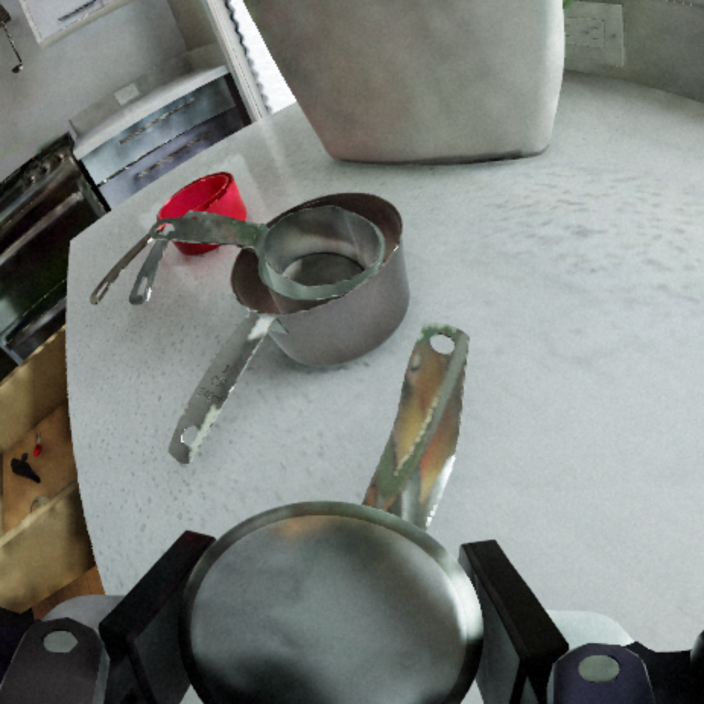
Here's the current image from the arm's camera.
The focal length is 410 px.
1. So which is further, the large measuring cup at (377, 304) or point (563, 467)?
the large measuring cup at (377, 304)
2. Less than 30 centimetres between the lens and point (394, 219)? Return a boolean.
true
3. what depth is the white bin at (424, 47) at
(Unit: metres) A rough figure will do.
approx. 0.20 metres
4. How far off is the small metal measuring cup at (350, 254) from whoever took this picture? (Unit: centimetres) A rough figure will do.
approx. 22 centimetres
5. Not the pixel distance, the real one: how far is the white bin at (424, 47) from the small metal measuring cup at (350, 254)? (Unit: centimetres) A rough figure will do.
approx. 14 centimetres
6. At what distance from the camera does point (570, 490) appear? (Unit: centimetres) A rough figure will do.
approx. 13 centimetres
